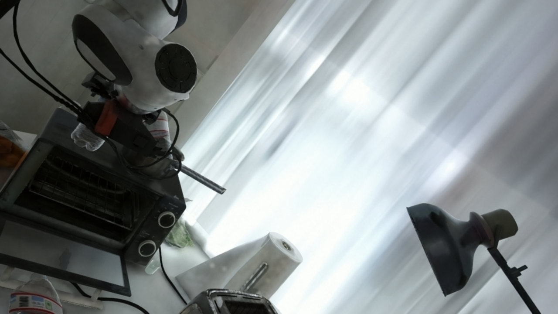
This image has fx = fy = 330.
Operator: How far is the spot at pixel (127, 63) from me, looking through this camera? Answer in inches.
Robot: 18.7
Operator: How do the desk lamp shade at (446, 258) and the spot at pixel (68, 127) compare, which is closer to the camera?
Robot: desk lamp shade at (446, 258)
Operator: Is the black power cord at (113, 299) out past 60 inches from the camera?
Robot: No.
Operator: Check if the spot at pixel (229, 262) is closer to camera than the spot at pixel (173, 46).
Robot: No.
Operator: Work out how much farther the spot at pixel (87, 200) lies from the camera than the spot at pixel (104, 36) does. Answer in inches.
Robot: 18.4
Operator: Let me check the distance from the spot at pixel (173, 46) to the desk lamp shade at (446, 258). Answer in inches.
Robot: 24.5
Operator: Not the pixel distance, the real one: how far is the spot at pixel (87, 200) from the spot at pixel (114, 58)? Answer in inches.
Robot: 23.5
